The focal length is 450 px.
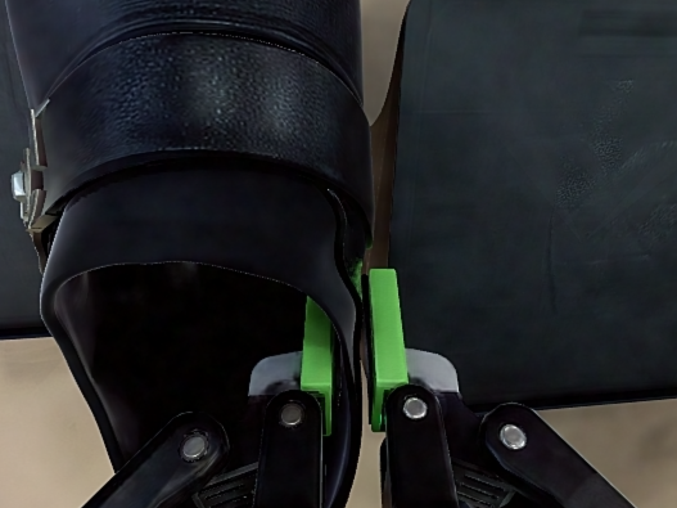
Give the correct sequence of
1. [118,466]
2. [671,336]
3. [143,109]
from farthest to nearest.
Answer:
[671,336] > [118,466] > [143,109]

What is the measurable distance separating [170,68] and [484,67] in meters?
0.160

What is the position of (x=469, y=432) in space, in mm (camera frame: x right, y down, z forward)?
(27, 37, 96)

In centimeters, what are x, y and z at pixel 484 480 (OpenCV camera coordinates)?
(2.9, 4.5, 9.1)

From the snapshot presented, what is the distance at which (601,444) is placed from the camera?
395 millimetres

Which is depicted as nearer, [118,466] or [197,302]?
[118,466]

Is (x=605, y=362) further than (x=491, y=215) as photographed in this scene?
Yes

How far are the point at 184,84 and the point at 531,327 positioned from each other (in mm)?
253

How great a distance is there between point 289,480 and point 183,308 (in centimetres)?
8.4

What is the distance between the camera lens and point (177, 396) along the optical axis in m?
0.160

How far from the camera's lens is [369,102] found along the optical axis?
30.3 centimetres

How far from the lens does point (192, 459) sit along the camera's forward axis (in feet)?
0.283

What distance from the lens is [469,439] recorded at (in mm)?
95

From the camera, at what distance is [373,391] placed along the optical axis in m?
0.105

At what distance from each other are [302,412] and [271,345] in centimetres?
7.3

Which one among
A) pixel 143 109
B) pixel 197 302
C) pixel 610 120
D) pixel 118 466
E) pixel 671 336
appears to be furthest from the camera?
pixel 671 336

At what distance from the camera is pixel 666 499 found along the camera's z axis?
41.8cm

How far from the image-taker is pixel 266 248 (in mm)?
72

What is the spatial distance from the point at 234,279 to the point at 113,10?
0.300ft

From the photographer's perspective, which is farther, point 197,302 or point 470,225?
point 470,225

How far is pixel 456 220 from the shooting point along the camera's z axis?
0.751 ft

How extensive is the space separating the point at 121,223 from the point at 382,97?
0.264 m

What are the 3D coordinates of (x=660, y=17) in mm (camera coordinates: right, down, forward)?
(139, -102, 191)
